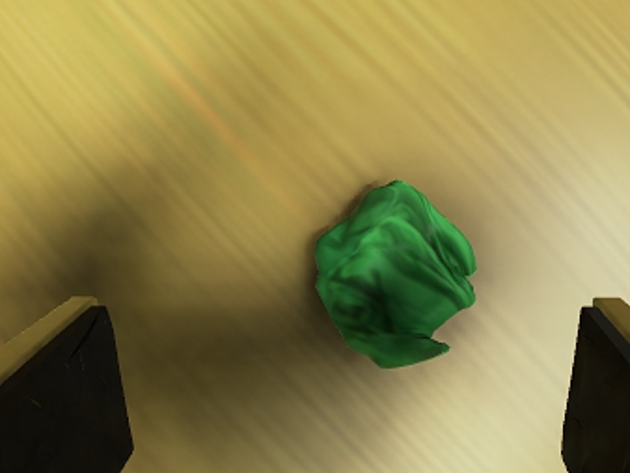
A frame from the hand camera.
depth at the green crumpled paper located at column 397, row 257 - 5.6 inches.
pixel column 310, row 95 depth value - 6.5 inches.
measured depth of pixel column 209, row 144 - 6.5 inches.
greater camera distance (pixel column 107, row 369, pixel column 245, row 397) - Pixel column 245, row 397.
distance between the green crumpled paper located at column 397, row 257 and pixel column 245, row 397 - 2.3 inches.
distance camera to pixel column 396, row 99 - 6.4 inches.
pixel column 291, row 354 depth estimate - 6.3 inches.
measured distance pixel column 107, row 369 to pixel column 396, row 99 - 4.3 inches.
